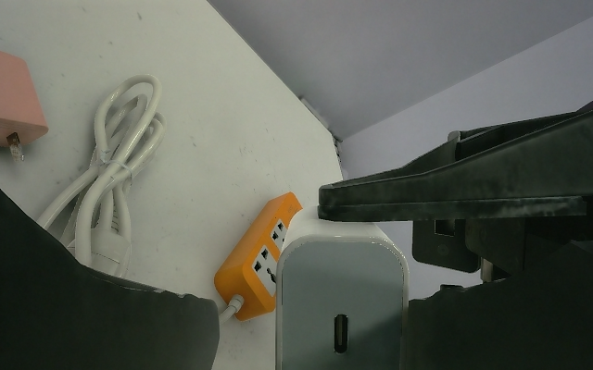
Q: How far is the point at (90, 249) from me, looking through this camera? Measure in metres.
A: 0.16 metres.
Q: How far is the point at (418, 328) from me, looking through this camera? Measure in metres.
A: 0.07 metres.
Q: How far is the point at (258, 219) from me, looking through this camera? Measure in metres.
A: 0.37 metres.
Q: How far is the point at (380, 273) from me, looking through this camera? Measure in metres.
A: 0.07 metres.
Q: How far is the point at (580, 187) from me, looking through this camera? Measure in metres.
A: 0.08 metres.
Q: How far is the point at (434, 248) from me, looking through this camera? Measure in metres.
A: 0.22 metres.
